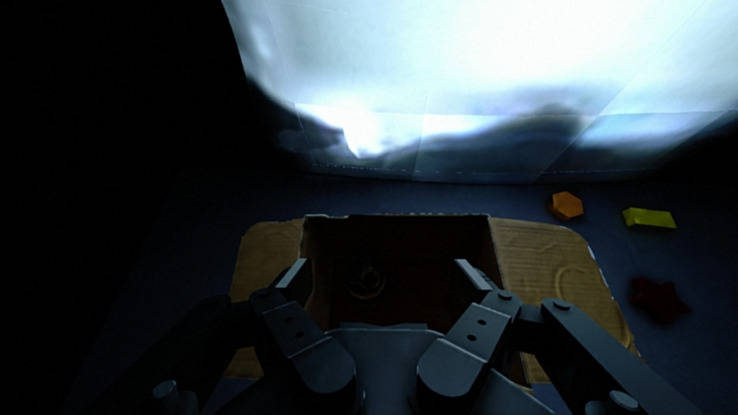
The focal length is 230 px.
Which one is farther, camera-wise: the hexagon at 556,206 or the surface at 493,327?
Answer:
hexagon at 556,206
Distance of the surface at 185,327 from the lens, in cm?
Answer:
8.0
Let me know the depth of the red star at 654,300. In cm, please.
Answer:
32.6
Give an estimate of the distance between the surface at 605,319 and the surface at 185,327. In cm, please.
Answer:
29.4
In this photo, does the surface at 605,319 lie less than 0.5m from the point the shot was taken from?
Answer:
Yes
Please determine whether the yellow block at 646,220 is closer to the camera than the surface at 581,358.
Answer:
No
